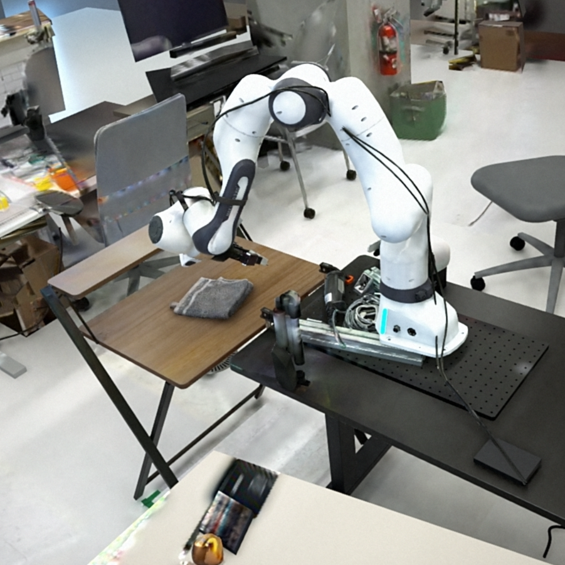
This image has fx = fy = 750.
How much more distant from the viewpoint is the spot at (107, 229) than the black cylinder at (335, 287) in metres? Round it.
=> 1.0 metres.
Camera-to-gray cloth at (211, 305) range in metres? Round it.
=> 2.1 metres.
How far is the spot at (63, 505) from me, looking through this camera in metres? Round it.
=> 2.5 metres.
